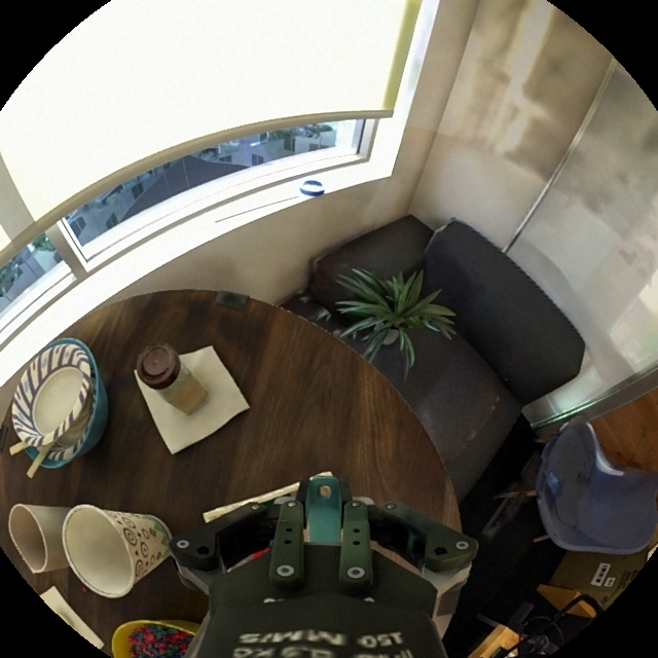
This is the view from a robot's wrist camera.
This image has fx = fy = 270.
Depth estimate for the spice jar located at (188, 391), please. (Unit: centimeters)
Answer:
About 25.7 cm.
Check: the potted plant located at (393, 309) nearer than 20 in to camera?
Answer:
No.
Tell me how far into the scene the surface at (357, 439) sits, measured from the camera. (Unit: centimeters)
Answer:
About 31.2 cm.
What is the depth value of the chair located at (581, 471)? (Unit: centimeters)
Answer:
About 85.4 cm.
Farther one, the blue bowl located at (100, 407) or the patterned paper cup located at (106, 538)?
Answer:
The blue bowl.
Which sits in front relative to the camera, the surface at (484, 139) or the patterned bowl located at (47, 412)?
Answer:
The patterned bowl located at (47, 412).
